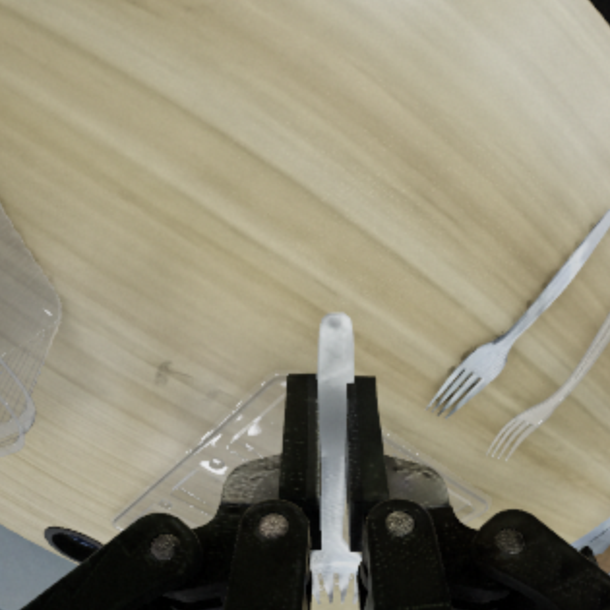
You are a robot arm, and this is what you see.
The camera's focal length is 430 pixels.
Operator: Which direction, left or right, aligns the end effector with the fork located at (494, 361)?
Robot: Right
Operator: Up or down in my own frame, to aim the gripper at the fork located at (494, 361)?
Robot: Down
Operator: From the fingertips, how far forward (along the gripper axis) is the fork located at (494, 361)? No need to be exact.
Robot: Roughly 4 inches
